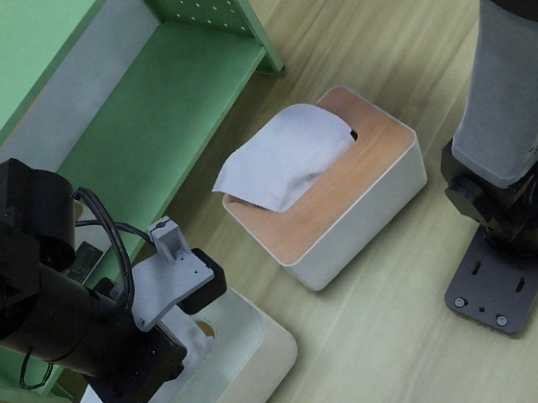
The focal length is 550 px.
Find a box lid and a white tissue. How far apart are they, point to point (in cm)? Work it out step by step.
Box lid: at (226, 355), depth ≈ 49.4 cm
White tissue: at (299, 154), depth ≈ 55.0 cm
Difference across the image ≈ 20.0 cm
Depth difference = 55.0 - 49.4 = 5.6 cm
Distance = sqrt(difference across the image^2 + depth difference^2) = sqrt(20.0^2 + 5.6^2) = 20.8 cm
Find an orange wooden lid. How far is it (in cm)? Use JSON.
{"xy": [371, 161], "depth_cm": 52.7}
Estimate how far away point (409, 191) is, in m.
0.57
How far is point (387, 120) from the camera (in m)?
0.54
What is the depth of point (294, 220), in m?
0.53
